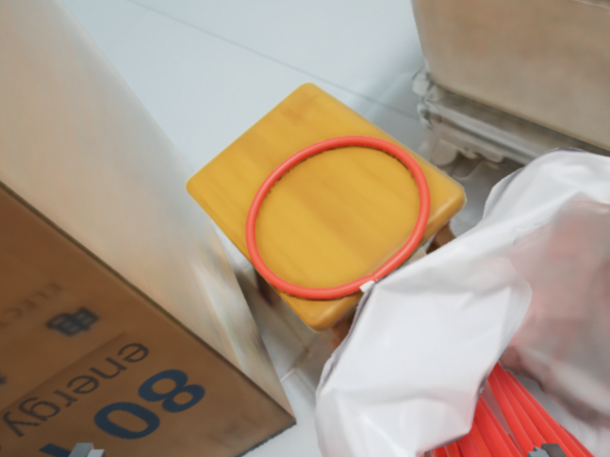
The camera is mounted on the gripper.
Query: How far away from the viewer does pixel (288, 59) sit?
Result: Pixel (288, 59) sits about 107.3 centimetres away.
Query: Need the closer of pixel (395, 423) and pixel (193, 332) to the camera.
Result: That would be pixel (395, 423).
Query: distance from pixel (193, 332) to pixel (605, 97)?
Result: approx 41.5 centimetres
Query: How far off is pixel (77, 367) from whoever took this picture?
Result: Maybe 49.2 centimetres.
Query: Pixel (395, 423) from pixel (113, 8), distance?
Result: roughly 127.2 centimetres
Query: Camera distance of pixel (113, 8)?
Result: Around 136.8 centimetres.
